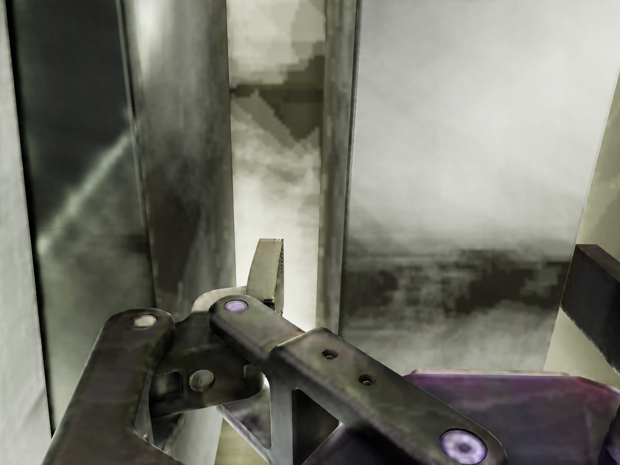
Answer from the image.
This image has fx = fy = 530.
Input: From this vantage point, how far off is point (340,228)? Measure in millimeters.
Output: about 149 millimeters
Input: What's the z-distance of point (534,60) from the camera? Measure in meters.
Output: about 0.120 meters
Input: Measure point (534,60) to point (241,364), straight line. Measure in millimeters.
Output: about 94 millimeters
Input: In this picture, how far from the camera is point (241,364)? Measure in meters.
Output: about 0.112 meters
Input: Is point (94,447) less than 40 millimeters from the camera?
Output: no
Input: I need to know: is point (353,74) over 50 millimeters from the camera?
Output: yes
